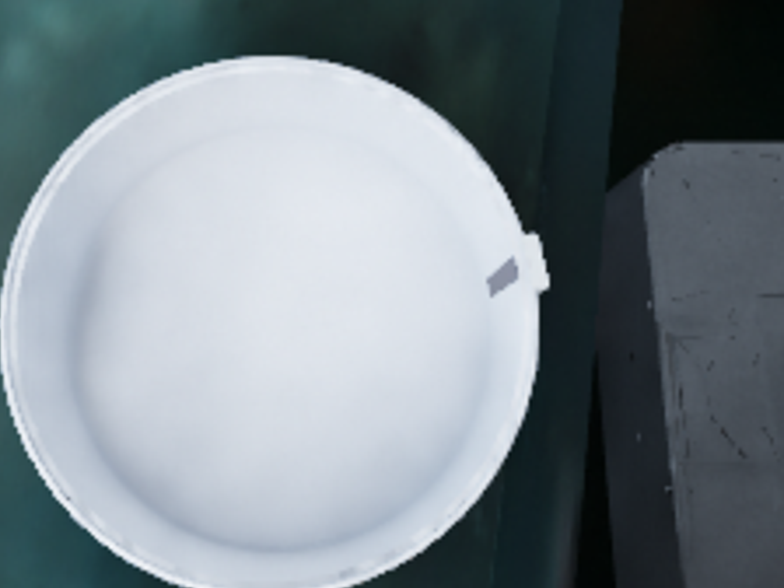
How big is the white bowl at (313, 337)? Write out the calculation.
Physical size ≈ 17.3 cm
Edges: (77, 519), (461, 135)
Apparent size = √((461 − 77)² + (519 − 135)²) = 543 px
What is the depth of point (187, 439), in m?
0.33
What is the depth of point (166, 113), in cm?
31.2
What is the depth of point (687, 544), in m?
0.77
